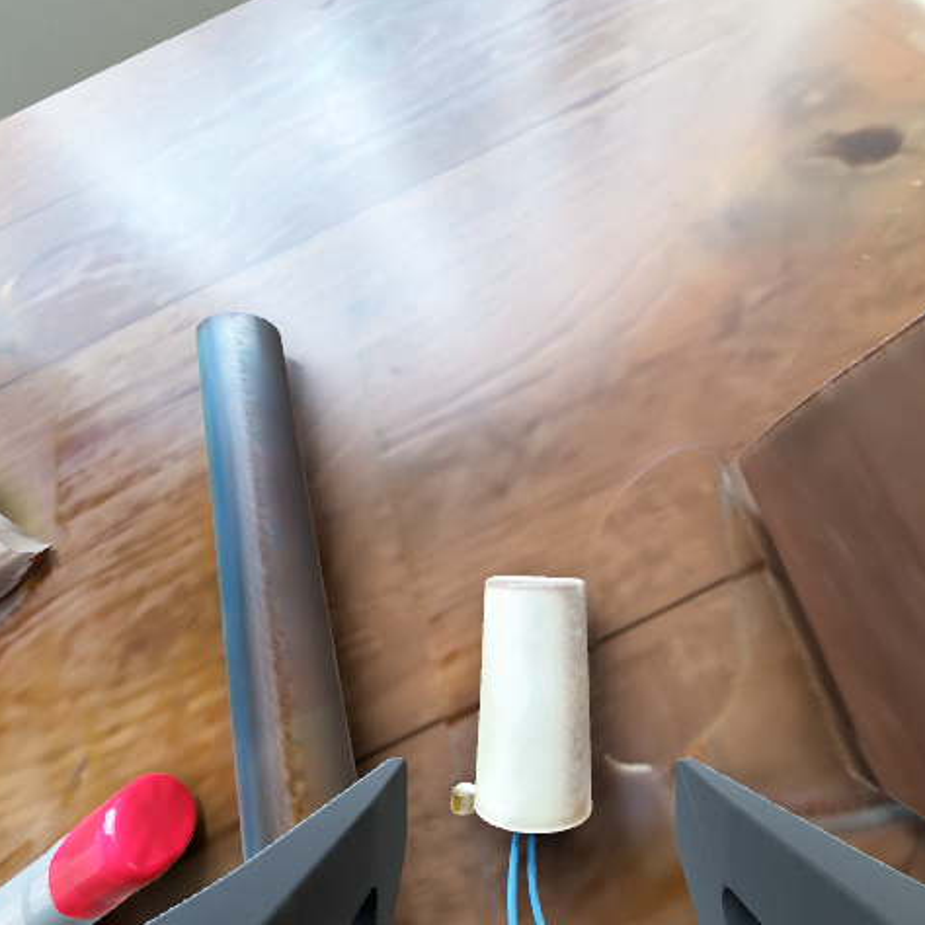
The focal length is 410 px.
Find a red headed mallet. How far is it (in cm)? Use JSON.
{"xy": [114, 855], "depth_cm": 10.0}
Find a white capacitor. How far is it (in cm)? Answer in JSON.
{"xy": [535, 789], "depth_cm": 8.9}
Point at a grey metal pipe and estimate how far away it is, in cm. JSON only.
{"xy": [280, 578], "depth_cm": 11.4}
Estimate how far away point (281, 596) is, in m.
0.112
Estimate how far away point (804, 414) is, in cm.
8.4
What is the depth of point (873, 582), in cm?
7.9
